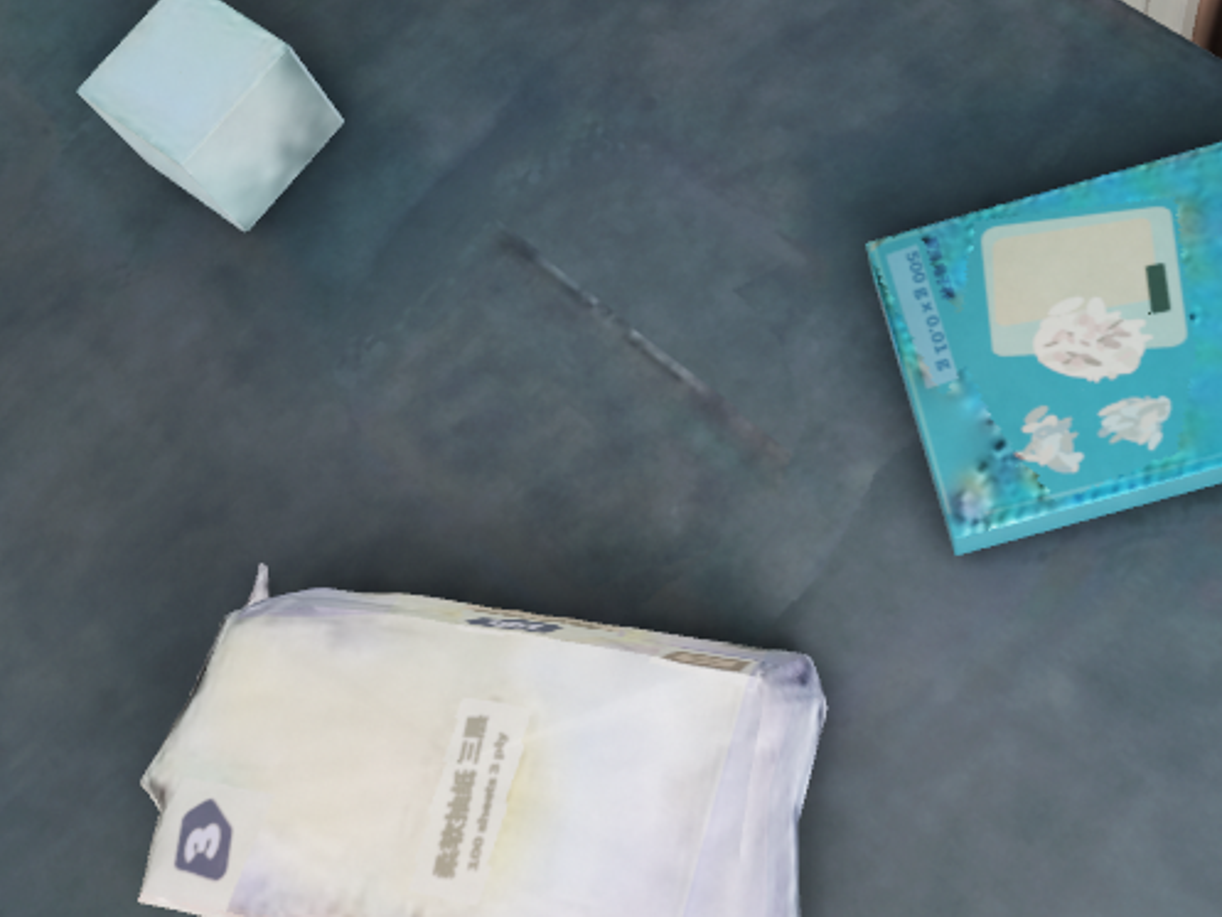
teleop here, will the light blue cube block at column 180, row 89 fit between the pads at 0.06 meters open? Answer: nope
